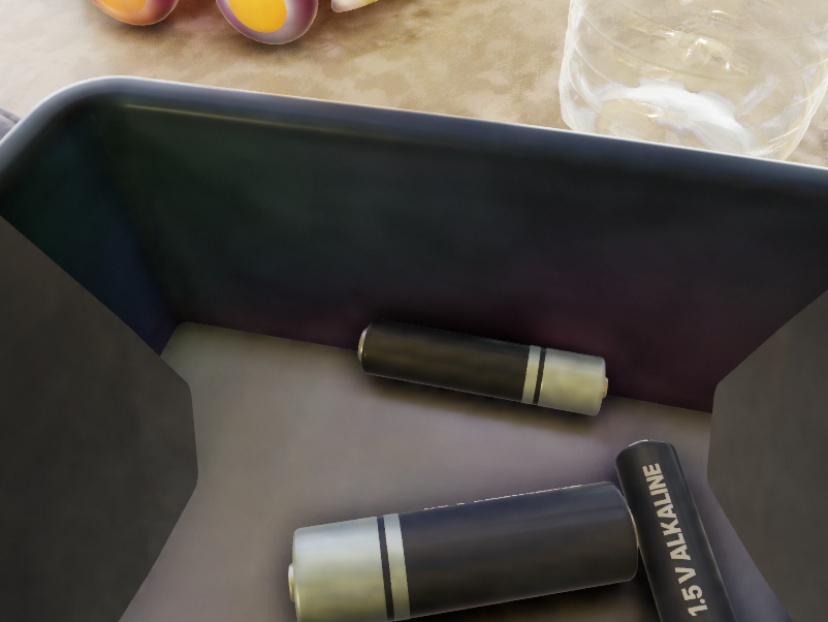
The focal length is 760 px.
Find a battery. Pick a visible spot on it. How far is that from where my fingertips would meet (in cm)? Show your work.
Where the fingertips would meet: pixel (452, 429), depth ≈ 8.1 cm
Battery: pixel (440, 354), depth ≈ 13.3 cm
Forward = object depth - fingertip depth = 13.3 - 8.1 = 5.2 cm
Right of the fingertips ≈ -0.1 cm
Down from the fingertips ≈ 0.1 cm
Straight-line distance = sqrt(forward^2 + right^2 + down^2) = sqrt(5.2^2 + (-0.1)^2 + 0.1^2) = 5.2 cm
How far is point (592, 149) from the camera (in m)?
0.118
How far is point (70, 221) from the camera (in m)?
0.124
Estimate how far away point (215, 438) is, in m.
0.132
